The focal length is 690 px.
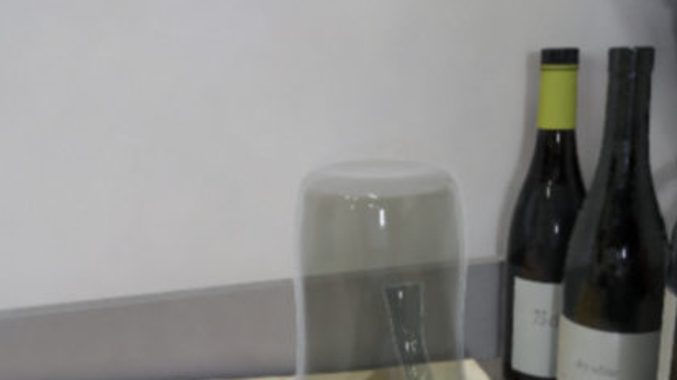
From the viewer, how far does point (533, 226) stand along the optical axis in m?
0.571

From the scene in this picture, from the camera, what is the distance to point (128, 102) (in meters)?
0.555

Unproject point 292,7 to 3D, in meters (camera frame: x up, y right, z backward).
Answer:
(0.152, -0.038, -0.576)

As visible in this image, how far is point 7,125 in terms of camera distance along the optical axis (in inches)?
21.05

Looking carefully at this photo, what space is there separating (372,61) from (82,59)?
0.237 metres

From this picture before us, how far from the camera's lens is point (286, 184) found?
60.2 centimetres

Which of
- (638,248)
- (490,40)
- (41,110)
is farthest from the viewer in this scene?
(490,40)

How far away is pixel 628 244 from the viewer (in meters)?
0.483

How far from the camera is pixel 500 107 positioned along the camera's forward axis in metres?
0.644

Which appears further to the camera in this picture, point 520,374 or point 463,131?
point 463,131

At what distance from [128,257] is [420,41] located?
313 mm

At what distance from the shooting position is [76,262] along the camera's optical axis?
0.567 m

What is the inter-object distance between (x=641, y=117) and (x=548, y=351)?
0.215 meters

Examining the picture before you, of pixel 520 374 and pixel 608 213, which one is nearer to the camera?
pixel 608 213

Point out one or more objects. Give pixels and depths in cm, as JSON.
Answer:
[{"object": "large transparent container", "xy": [359, 331], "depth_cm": 42.1}]

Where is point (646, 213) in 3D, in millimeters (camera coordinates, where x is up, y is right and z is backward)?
(-17, 219, -486)

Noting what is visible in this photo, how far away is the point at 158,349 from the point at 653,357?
15.37 inches

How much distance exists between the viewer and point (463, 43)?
0.622m
